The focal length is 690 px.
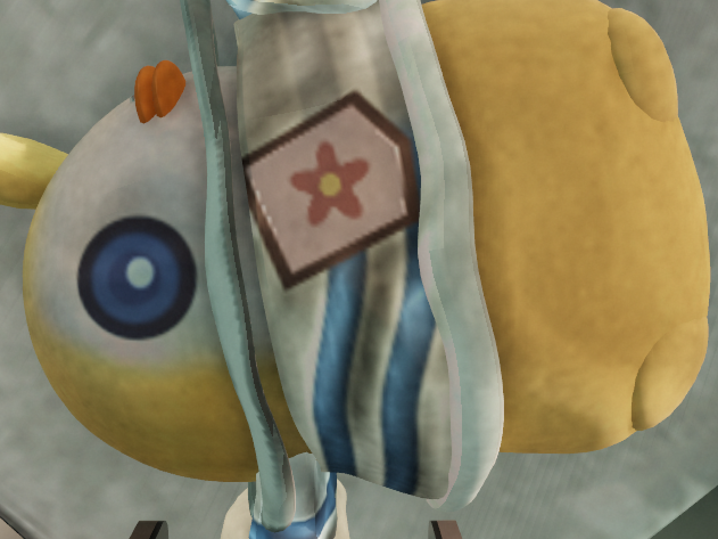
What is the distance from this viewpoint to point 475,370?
11.6 centimetres

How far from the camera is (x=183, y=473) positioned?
15.4 centimetres

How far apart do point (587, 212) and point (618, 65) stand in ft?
0.086

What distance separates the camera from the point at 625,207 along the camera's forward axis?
12.9 cm

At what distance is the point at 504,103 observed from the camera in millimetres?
126

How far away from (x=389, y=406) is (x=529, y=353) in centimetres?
2.9

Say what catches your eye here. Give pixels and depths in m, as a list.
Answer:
- yellow plush toy (338, 274): 0.120 m

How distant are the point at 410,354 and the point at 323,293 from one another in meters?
0.018

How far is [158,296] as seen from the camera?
0.429 feet

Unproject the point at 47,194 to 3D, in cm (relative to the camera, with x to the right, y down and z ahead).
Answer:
(-6.9, -1.7, 15.1)

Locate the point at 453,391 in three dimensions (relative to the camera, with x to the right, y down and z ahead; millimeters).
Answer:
(16, 21, 120)

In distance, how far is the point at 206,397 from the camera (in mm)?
134

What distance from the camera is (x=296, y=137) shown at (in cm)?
12.6

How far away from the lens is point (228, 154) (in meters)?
0.124

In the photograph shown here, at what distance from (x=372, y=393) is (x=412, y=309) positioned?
1.9 centimetres
